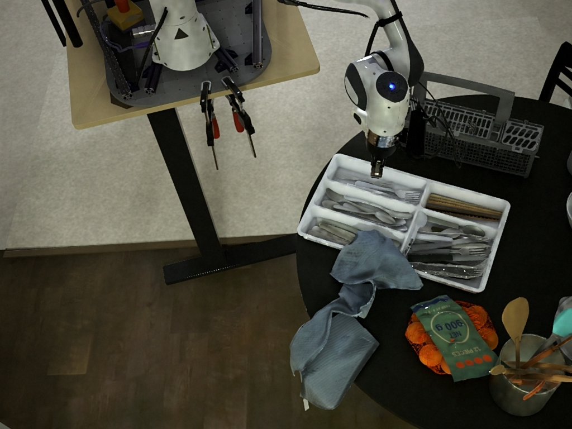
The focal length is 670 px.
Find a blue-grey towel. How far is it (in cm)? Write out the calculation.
Pixel: (325, 367)
Edge pixels: (301, 382), (397, 246)
Size in the image = sqrt((397 - 301)^2 + (382 - 246)^2) = 166 px
Actual size ≈ 41.7 cm
Distance = focal length * actual size / size in the image = 670 * 41.7 / 166 = 168.3 cm
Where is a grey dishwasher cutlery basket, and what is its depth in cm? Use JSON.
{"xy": [507, 96], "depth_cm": 173.3}
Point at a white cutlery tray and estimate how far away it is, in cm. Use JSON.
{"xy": [390, 175], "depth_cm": 188.5}
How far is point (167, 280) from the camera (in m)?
2.614
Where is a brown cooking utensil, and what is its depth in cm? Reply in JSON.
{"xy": [563, 378], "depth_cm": 133.2}
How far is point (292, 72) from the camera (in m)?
1.817
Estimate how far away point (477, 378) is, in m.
1.570
